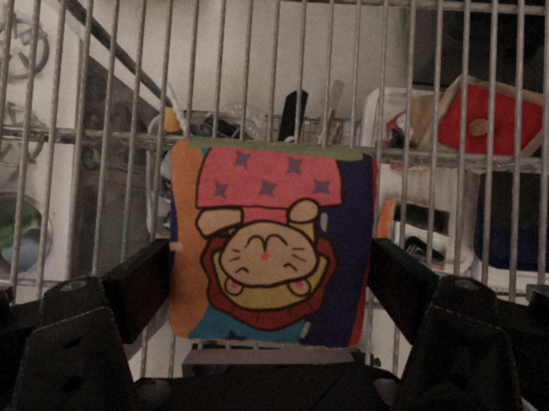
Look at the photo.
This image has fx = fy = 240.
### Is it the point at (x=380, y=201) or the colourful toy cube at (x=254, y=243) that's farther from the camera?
The point at (x=380, y=201).

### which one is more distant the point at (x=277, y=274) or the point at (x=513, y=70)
The point at (x=513, y=70).

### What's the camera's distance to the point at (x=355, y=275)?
8.8 cm.

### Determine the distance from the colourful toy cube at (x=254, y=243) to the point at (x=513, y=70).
72.3 cm.

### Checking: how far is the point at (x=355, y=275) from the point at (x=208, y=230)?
5.8 cm.

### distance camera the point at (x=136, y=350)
70.7 cm.

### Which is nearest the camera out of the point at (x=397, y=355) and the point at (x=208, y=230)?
The point at (x=208, y=230).

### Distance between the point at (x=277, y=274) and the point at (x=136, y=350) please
85.0 cm.

